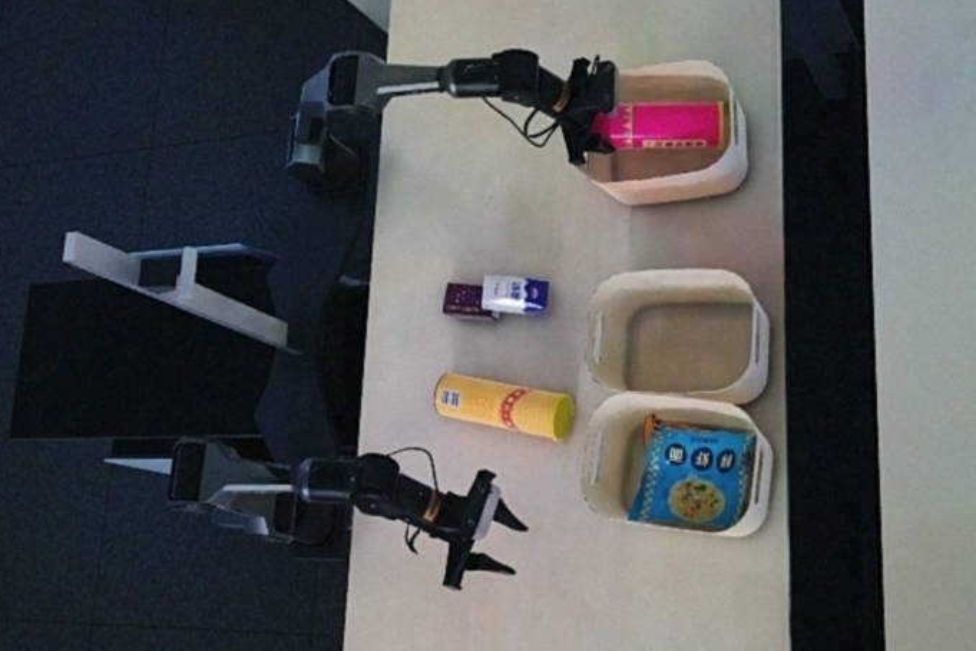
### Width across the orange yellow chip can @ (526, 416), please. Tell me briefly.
Roughly 0.06 m.

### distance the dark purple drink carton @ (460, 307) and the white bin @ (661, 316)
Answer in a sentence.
That's roughly 0.33 m.

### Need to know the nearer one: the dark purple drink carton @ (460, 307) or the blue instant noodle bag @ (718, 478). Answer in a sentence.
That would be the blue instant noodle bag.

